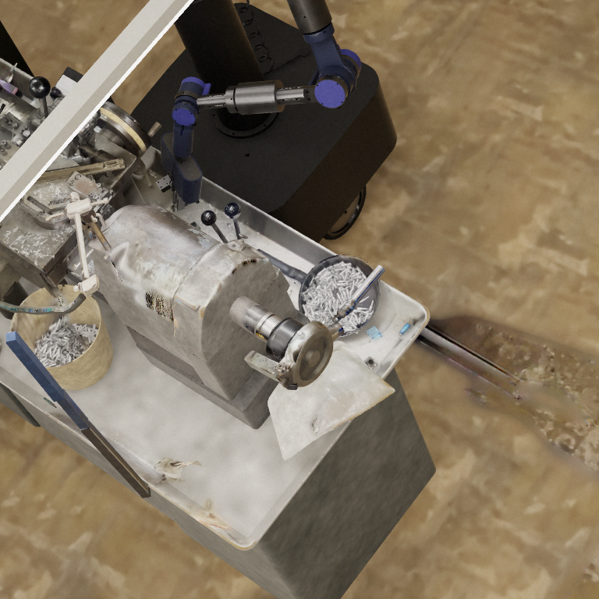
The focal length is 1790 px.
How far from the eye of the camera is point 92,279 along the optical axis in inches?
138.62

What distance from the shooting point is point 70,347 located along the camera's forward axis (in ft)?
13.73

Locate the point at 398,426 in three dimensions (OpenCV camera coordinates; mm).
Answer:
(244, 311, 4395)

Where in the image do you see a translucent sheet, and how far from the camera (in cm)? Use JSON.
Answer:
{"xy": [365, 390], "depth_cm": 393.3}

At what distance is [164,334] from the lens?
12.520 ft

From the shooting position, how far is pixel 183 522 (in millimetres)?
4653

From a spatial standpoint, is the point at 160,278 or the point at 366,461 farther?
the point at 366,461

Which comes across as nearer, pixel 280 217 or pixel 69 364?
pixel 69 364

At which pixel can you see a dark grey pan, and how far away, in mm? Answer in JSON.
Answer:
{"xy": [293, 274], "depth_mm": 4134}

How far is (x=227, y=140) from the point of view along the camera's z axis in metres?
4.91

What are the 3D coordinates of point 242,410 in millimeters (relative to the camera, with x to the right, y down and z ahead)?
(-124, 243, 3924)

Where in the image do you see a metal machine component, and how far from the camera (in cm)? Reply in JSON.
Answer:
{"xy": [314, 347], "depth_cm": 364.2}

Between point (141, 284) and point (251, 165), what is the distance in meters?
1.17

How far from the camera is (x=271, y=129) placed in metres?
4.89

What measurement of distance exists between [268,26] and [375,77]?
377 millimetres

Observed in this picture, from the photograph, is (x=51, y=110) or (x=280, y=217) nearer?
(x=51, y=110)

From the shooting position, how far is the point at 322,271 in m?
4.13

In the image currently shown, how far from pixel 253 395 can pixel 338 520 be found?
0.59 m

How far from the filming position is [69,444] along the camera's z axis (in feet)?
16.35

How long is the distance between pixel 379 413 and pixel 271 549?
41.6 cm
